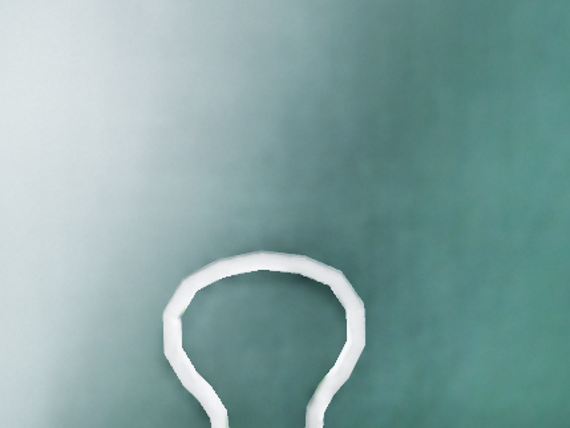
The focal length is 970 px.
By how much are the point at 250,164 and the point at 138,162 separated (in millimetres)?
11

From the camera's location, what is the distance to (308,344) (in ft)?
0.347

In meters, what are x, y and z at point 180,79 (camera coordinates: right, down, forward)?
(-0.011, -0.014, 0.097)

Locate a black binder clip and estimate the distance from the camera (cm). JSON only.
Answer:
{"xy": [217, 273], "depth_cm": 10.1}

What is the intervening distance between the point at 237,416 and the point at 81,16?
0.046m

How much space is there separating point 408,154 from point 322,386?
1.06 inches

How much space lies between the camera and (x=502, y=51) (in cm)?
9.8

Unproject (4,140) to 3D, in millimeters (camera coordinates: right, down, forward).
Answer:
(-29, -8, 97)

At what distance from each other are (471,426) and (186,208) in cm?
4.1

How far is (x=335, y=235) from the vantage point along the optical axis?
0.336ft

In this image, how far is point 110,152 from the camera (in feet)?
0.323

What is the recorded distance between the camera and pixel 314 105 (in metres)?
0.098

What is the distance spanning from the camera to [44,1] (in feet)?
0.307

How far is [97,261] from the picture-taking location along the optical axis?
10.2cm

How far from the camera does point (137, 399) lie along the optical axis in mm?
106
